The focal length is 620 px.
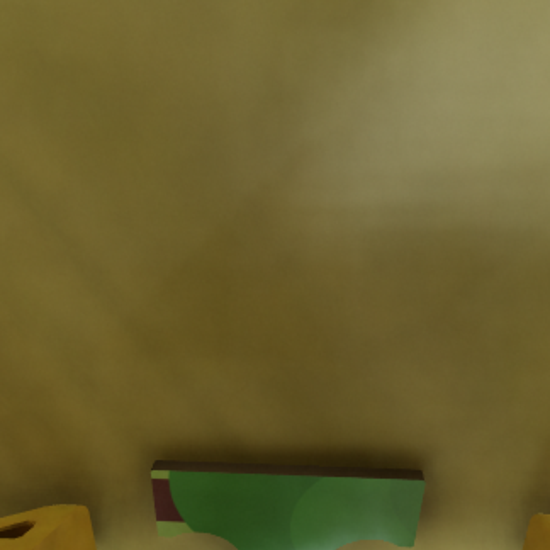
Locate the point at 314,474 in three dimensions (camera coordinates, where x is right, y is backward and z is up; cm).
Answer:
(0.6, -9.0, -3.1)

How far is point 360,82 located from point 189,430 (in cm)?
5.3

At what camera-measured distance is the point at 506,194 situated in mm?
76

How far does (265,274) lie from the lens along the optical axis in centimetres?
8.1

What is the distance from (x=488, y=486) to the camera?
93 mm

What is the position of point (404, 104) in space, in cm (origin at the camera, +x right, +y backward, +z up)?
(1.4, -7.3, 1.8)

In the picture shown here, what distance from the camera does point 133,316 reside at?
0.08 m

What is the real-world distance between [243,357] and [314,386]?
0.44 inches

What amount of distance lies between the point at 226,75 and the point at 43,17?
0.02m

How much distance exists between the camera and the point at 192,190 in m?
0.08

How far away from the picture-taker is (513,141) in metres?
0.07

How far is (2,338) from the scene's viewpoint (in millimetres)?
86

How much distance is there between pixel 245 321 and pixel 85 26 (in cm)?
3.9

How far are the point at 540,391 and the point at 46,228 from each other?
0.232 feet

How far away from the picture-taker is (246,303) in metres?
0.08

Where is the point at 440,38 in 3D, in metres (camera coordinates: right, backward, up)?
(0.017, -0.071, 0.024)

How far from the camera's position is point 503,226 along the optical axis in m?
0.08
